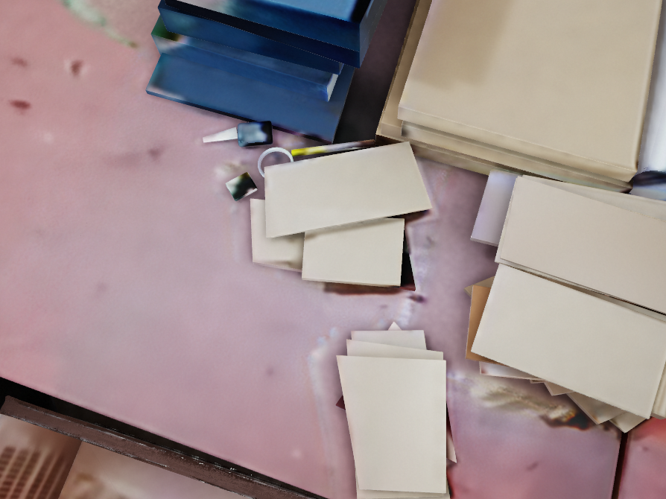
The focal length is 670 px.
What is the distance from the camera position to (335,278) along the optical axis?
64.4 cm

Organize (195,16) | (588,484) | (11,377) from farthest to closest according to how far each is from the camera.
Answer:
(195,16)
(11,377)
(588,484)

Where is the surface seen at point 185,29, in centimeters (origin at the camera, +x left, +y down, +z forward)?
(15.7, -23.5, 71.4)

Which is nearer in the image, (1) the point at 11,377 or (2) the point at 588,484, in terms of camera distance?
(2) the point at 588,484

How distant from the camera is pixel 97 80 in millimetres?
758

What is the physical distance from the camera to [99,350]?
2.122 ft

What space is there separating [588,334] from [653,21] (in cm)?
31.6

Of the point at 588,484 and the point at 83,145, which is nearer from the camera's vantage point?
the point at 588,484

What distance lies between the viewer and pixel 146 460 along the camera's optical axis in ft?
3.39

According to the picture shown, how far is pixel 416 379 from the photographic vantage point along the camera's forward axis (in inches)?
23.75

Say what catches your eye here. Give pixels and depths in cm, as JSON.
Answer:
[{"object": "small card", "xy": [382, 169], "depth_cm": 67.5}]

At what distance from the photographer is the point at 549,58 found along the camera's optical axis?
2.097 feet

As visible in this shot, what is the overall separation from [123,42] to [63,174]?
0.576 feet

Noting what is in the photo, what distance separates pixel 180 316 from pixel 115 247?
0.341 feet

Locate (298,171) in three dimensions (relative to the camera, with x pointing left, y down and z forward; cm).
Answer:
(3.5, -7.9, 68.3)

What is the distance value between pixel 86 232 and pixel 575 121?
0.49 metres

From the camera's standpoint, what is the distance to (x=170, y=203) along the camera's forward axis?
69.9cm

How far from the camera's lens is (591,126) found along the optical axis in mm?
612
